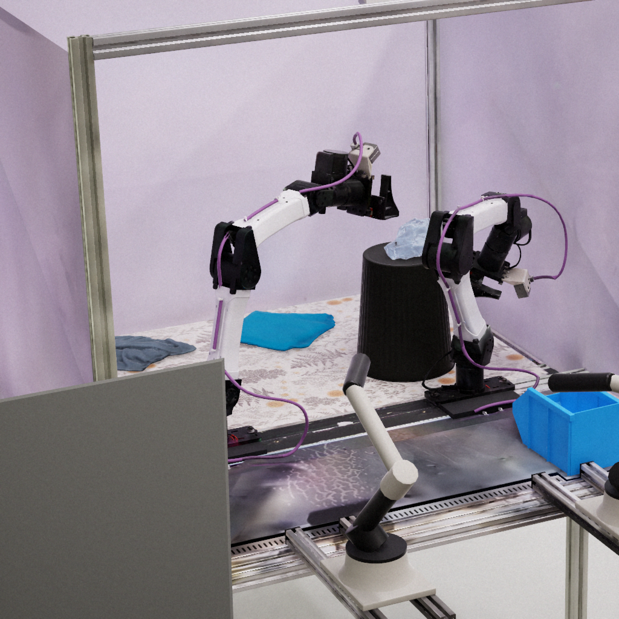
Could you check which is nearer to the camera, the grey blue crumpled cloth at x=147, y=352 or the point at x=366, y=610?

The nearer one is the point at x=366, y=610.

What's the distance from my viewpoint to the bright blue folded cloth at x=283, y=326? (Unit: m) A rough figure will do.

Approximately 4.7 meters.

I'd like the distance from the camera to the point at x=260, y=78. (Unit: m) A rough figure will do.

4.7 meters or so.

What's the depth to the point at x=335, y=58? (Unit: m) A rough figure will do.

4.8 meters.

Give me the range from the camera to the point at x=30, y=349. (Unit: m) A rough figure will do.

Looks like 4.1 meters.

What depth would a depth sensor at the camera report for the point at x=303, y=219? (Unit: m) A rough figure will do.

I'd say 4.9 meters.

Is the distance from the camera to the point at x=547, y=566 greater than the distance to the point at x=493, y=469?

Yes

